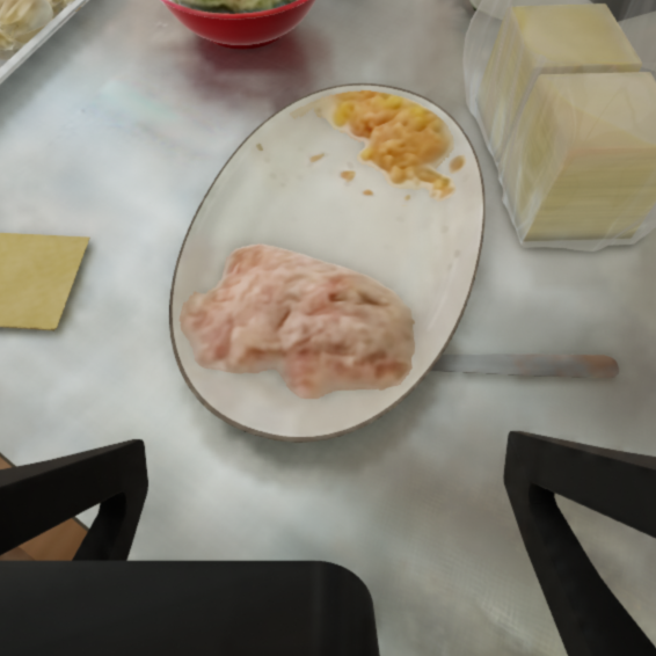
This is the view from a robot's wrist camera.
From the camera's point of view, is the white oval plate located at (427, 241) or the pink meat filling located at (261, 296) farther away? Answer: white oval plate
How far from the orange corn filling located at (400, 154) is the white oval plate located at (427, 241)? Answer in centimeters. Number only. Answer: 8.6
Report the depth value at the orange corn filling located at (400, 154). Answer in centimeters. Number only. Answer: 42.0
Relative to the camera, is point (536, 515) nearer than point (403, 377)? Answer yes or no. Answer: yes
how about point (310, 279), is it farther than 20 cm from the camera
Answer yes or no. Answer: yes
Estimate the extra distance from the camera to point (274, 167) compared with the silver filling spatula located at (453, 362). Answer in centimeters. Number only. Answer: 7.1
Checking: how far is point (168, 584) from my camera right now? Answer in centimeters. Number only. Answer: 4.8
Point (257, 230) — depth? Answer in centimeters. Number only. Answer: 38.7
